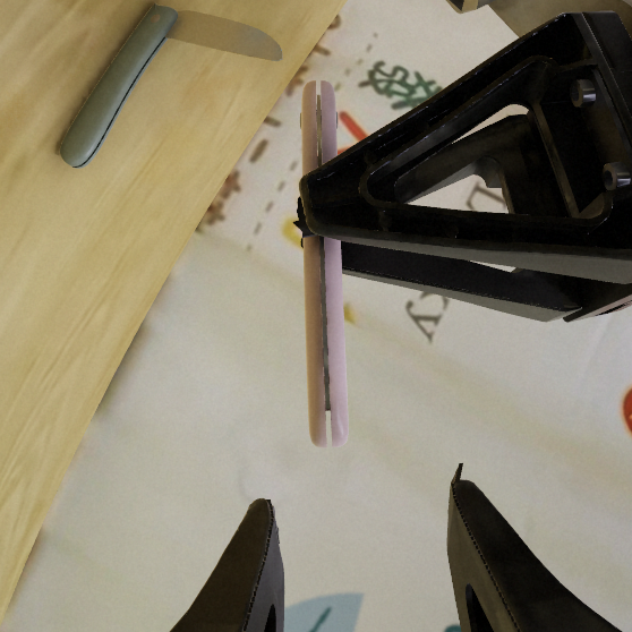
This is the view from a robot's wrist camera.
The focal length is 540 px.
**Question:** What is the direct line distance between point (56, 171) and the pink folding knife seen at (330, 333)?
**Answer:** ~7.5 inches

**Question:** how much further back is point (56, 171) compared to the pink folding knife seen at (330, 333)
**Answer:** Around 4.7 inches deeper.

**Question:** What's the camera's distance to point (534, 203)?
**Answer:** Roughly 5.7 inches from the viewpoint.

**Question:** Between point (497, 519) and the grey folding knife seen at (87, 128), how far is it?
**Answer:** Somewhere around 9.0 inches.

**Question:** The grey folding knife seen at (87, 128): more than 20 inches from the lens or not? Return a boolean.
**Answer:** false

